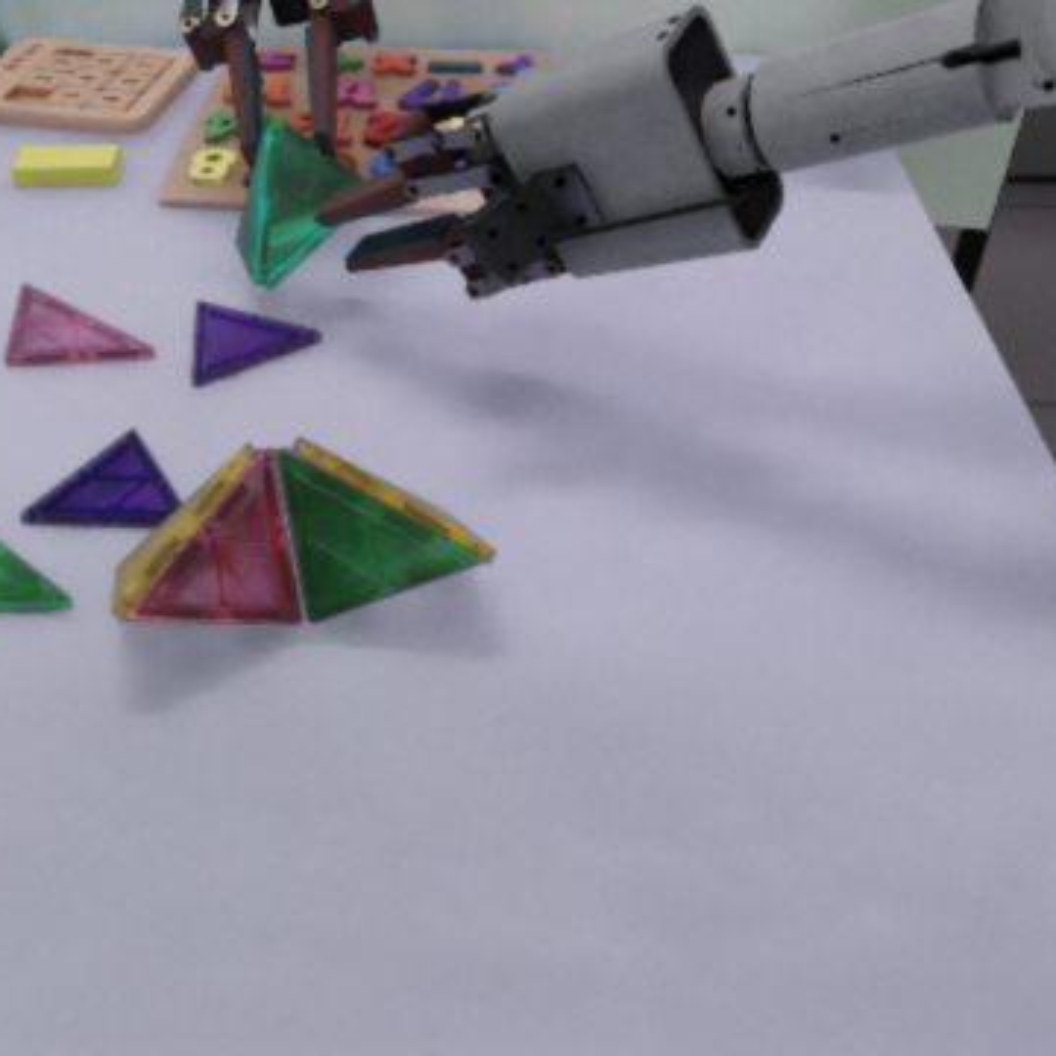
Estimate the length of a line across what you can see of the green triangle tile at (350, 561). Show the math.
Actual span: about 5.1 cm
Edge pixels: (317, 624), (381, 504)
Span in the image = sqrt((381 - 317)^2 + (624 - 504)^2) = 136 px
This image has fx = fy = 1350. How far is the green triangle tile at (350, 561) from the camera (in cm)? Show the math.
Distance from the camera = focal length * actual span / span in the image = 1350 * 5.1 / 136 = 50.6 cm
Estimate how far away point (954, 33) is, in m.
0.418
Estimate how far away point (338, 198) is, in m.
0.624
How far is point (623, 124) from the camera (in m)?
0.490
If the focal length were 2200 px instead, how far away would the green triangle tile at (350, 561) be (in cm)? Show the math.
Distance from the camera = focal length * actual span / span in the image = 2200 * 5.1 / 136 = 82.5 cm
